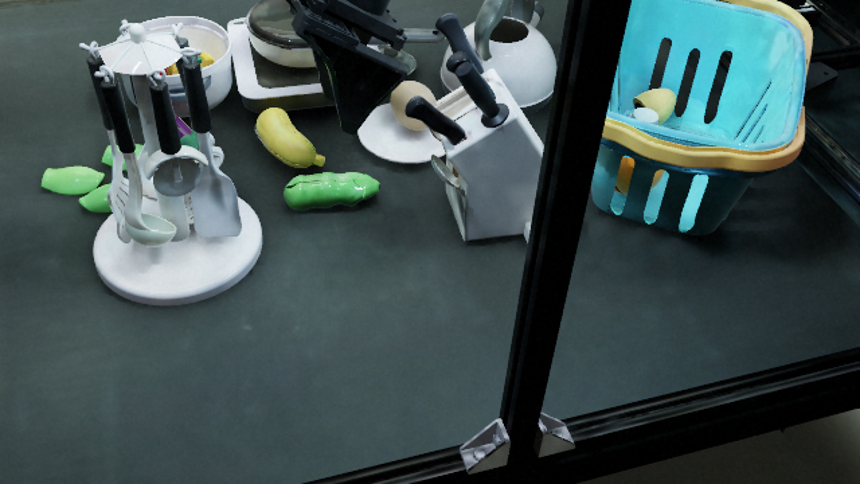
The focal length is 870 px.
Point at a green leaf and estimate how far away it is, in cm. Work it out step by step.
Pixel: (66, 182)
Opposite edges: (41, 180), (101, 180)
Size in pixels = 101 - 41 = 60 px
Actual size: about 5.3 cm
Distance from the camera = focal length * actual size / size in pixels = 870 * 5.3 / 60 = 76.8 cm
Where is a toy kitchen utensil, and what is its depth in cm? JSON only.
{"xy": [175, 182], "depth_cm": 66.6}
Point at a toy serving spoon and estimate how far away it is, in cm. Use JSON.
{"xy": [155, 227], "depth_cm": 71.8}
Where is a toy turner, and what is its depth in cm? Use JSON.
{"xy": [212, 209], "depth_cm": 71.9}
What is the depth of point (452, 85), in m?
0.92
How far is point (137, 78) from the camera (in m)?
0.63
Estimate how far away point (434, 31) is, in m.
0.90
